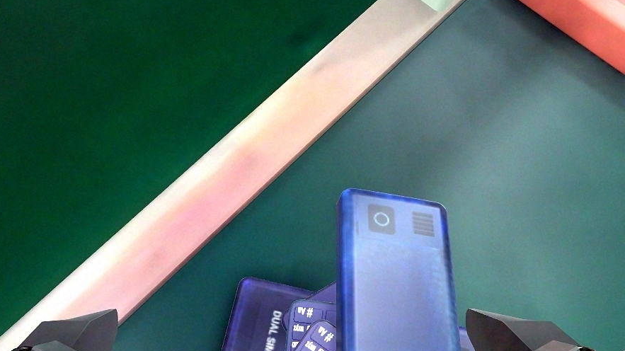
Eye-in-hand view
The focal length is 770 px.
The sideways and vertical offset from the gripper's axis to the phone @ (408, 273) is 5.8 centimetres to the right and 2.1 centimetres down.
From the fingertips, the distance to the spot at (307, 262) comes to 18.4 centimetres.
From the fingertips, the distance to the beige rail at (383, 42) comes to 28.0 centimetres.
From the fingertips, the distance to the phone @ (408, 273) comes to 12.9 centimetres.
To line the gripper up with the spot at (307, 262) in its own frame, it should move 1.5 centimetres to the right and 3.4 centimetres down.
